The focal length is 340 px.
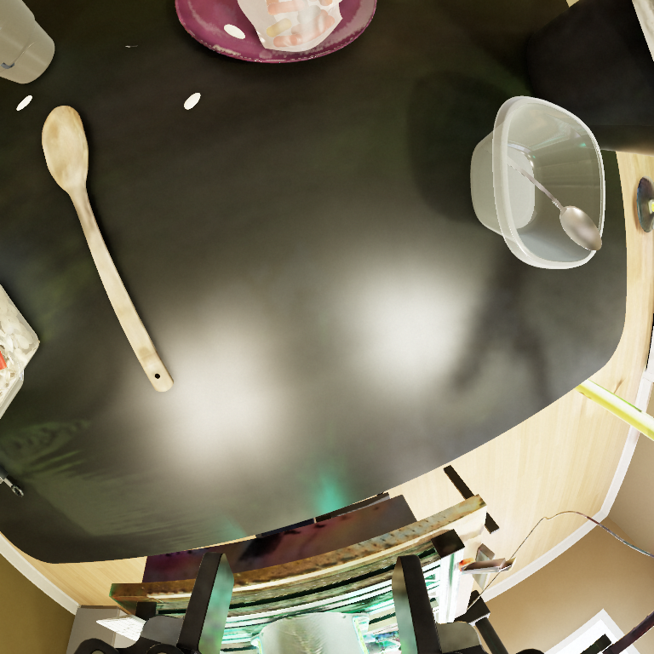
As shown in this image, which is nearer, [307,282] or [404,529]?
[307,282]

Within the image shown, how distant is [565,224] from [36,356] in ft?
1.91

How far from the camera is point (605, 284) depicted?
39.7cm

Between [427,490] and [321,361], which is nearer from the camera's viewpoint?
[321,361]

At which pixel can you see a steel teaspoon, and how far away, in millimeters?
[580,228], 274 millimeters

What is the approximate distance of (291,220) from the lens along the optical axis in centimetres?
28.8

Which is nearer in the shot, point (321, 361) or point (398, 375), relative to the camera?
point (321, 361)

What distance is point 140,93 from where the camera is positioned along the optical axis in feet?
0.72

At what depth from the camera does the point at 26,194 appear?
0.22 meters

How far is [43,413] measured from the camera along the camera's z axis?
0.29m

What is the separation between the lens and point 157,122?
9.21 inches

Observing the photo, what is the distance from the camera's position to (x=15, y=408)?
0.903 ft

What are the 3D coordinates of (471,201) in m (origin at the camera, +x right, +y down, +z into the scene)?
(0.152, -0.132, 0.315)

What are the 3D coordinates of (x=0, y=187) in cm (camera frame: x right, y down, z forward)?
(-33.7, -14.4, 20.7)

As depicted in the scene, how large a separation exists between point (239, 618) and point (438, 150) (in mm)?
629

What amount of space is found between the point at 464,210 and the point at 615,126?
0.690 feet

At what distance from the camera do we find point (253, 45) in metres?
0.22

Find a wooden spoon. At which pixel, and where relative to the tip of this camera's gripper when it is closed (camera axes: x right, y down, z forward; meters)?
[60,152], offset (-0.243, -0.245, 0.115)

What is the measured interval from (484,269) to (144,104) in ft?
1.26

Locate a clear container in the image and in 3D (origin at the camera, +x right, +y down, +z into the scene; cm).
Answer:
[15,346], at (-28.8, 1.8, 21.6)
